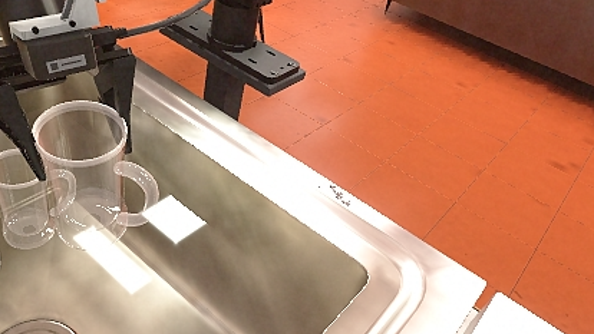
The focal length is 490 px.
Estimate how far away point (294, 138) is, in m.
2.00
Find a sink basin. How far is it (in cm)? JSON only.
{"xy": [211, 192], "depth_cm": 54.7}
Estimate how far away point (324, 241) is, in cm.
46.1
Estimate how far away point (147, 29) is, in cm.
36.1
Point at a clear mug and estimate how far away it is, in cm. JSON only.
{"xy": [92, 129], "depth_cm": 44.1}
